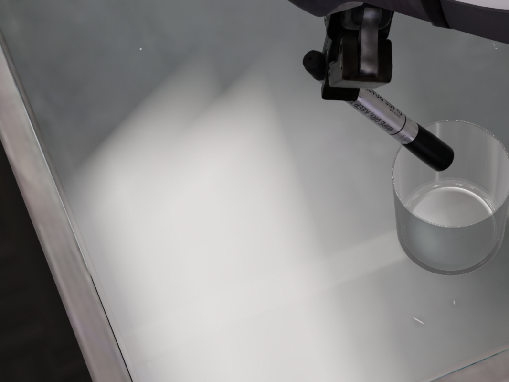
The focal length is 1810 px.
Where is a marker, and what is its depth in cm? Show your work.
Pixel: (371, 99)
Opposite edges: (375, 124), (391, 103)
Span in pixels = √((391 - 375)² + (124 - 103)²) = 26 px
Physical span ≈ 1.6 cm
Distance = focal length · physical span / span in pixels = 1810 · 1.6 / 26 = 111.4 cm
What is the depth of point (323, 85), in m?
1.061
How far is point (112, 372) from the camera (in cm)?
126.0
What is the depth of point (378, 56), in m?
0.968
